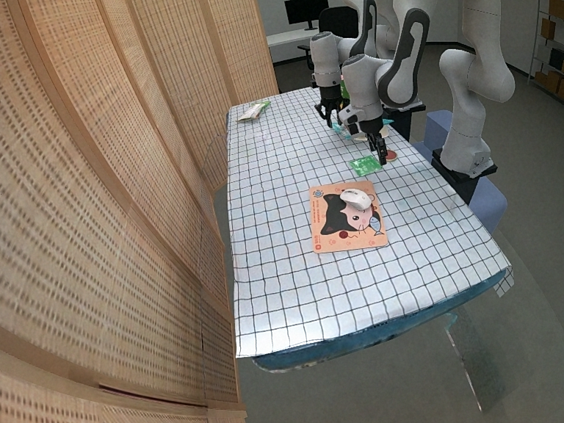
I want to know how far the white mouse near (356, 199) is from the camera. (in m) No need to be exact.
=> Its depth is about 0.74 meters.
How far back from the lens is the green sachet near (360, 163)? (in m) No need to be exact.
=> It's 0.88 meters away.
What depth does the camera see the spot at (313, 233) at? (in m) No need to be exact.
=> About 0.73 meters from the camera.
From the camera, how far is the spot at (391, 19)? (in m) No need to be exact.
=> The camera is 0.79 meters from the spot at (391, 19).
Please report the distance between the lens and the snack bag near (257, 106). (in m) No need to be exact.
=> I'd estimate 1.31 meters.
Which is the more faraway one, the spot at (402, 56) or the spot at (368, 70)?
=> The spot at (368, 70) is further.
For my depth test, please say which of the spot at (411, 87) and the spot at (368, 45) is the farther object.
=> My answer is the spot at (368, 45).
